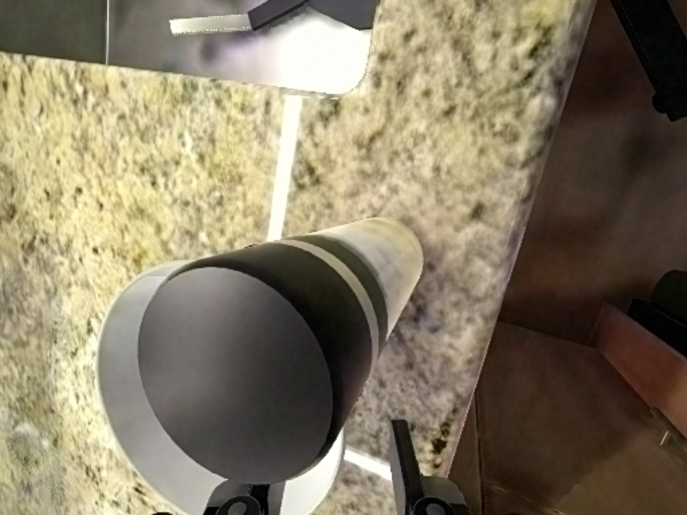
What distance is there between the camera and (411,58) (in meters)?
0.164

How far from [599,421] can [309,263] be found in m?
0.669

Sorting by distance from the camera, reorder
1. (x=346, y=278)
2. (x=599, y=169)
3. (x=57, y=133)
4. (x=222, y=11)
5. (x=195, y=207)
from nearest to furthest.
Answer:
(x=346, y=278)
(x=195, y=207)
(x=57, y=133)
(x=222, y=11)
(x=599, y=169)

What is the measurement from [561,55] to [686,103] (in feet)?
2.830

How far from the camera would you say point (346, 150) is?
0.182m

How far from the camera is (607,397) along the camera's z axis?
613mm

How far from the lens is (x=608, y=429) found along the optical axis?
1.697 ft

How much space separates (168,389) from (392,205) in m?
0.137

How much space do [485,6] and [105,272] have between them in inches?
11.61

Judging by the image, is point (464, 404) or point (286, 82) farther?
point (286, 82)

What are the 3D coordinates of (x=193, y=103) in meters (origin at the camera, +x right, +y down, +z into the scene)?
(-0.092, -0.095, 0.209)

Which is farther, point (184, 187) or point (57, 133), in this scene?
point (57, 133)

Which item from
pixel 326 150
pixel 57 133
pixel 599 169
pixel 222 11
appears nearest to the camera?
pixel 326 150

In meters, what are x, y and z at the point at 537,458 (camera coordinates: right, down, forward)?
(0.245, 0.254, 0.429)

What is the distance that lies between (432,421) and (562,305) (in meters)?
0.921

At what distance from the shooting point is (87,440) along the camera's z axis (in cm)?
30.1

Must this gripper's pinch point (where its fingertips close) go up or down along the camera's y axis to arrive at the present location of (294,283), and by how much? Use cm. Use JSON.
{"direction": "up", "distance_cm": 6.9}

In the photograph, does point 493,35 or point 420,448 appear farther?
point 420,448

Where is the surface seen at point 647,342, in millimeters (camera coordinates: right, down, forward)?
(605, 170, 675)

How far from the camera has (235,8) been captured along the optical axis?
35.3 cm

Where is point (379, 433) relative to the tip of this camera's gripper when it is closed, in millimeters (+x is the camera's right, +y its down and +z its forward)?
(23, 32, 64)

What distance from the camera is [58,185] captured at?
26.0 centimetres

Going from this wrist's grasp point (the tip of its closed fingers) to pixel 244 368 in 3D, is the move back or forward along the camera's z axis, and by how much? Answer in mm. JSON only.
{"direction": "back", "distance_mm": 77}

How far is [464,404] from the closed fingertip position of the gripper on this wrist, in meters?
0.084

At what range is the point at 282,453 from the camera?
0.208ft

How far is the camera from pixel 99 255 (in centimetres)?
25.7

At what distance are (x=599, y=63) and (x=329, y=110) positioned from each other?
0.973 metres
